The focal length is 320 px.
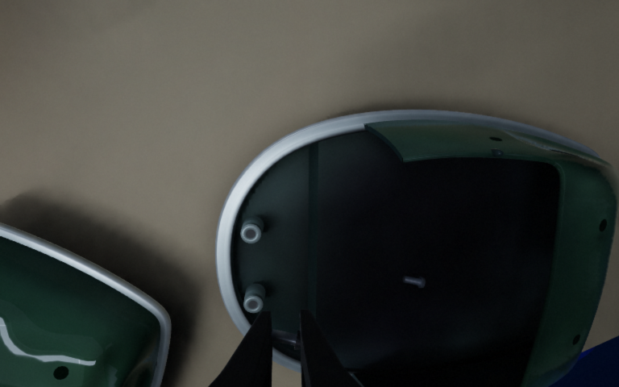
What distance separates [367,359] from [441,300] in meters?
0.050

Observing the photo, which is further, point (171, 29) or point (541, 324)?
point (171, 29)

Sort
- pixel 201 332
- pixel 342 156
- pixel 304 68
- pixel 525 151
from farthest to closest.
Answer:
1. pixel 201 332
2. pixel 304 68
3. pixel 342 156
4. pixel 525 151

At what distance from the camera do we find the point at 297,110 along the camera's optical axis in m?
0.167

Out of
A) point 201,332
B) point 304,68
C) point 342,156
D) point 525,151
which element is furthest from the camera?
point 201,332

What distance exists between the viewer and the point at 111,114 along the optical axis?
0.528 feet

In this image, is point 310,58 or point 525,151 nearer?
point 525,151

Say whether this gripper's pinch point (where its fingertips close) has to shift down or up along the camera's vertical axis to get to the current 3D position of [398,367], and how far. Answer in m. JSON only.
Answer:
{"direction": "down", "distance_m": 0.052}

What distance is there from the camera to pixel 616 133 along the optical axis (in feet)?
0.595

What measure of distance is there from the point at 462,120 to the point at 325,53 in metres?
0.074

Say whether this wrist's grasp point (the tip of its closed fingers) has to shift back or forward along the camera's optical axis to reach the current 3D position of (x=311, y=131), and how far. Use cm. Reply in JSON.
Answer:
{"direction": "forward", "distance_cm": 3.5}

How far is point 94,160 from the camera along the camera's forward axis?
166 mm

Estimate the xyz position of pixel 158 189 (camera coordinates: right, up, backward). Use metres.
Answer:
(-0.082, 0.002, -0.172)

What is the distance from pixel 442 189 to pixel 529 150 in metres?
0.040

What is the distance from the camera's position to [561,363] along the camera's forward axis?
140mm

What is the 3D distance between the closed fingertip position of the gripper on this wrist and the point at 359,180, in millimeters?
72

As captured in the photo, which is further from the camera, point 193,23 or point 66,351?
point 193,23

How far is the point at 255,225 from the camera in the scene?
0.139m

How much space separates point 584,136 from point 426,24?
0.370 feet

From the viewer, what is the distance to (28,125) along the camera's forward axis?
15.9cm

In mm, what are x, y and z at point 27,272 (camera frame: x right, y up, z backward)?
(-118, -33, -132)

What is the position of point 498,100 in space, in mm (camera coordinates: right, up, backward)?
(103, 51, -173)

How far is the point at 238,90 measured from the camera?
0.163 m

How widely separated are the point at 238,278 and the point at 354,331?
6.6 cm

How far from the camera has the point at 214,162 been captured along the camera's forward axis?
0.558 feet

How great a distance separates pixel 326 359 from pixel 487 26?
0.178m

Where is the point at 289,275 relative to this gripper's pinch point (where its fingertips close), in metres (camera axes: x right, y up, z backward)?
(-0.002, 0.002, -0.056)
